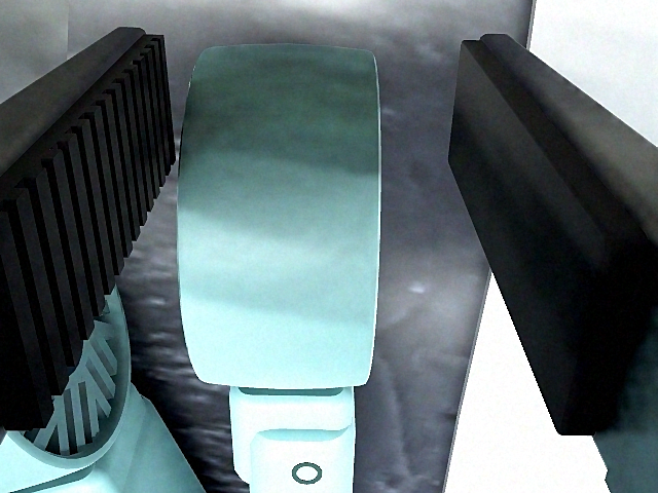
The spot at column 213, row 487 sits 21.5 centimetres from the camera.
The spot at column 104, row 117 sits 7.6 centimetres from the camera.
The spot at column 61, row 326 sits 6.5 centimetres from the camera.
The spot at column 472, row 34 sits 15.6 centimetres from the camera.
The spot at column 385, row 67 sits 15.9 centimetres from the camera.
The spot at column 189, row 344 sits 11.4 centimetres from the camera.
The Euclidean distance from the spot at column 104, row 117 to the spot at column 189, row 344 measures 4.9 centimetres.
